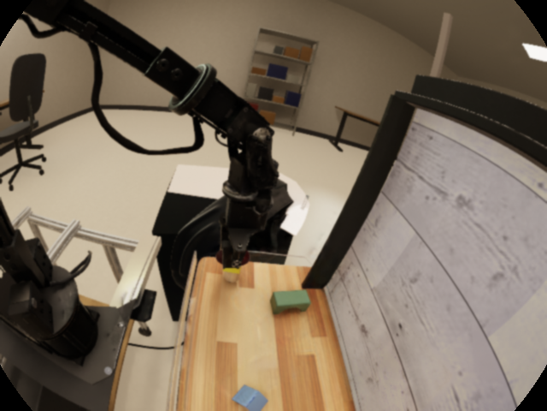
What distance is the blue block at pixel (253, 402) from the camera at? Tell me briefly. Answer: The depth is 19.2cm.
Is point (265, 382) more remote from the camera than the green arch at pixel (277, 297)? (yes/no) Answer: no
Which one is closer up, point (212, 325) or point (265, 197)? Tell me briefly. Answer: Pretty sure it's point (265, 197).
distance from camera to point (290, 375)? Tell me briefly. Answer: It's about 24.6cm away.
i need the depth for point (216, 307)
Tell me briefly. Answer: Close to 31.9cm.
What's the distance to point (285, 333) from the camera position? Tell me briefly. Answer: The depth is 30.6cm.
